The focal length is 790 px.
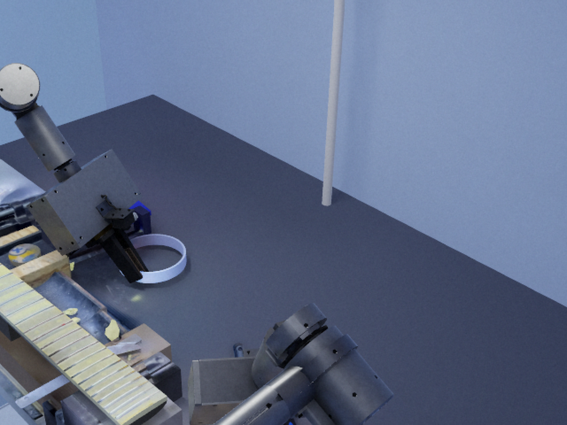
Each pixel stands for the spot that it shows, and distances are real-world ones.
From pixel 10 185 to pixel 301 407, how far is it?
88.7 centimetres

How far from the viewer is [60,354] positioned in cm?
88.5

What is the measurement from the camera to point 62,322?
93.2cm

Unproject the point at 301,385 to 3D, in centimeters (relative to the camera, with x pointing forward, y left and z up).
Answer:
(59.9, -1.4, -13.1)

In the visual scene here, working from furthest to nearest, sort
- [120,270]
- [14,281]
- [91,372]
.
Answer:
[120,270] → [14,281] → [91,372]

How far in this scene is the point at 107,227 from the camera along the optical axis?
1.10 m

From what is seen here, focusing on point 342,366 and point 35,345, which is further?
point 35,345

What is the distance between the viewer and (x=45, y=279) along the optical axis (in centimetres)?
110.7

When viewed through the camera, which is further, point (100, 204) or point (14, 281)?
point (100, 204)

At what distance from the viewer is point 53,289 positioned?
1.09 metres

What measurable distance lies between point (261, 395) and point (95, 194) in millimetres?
586

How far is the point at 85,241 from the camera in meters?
1.06

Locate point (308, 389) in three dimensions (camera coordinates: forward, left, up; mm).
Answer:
(602, -19, -134)

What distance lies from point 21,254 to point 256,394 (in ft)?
2.08

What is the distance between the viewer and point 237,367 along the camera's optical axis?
29.72 inches

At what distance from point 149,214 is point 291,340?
67.9cm

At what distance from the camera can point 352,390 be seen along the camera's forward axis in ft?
1.96
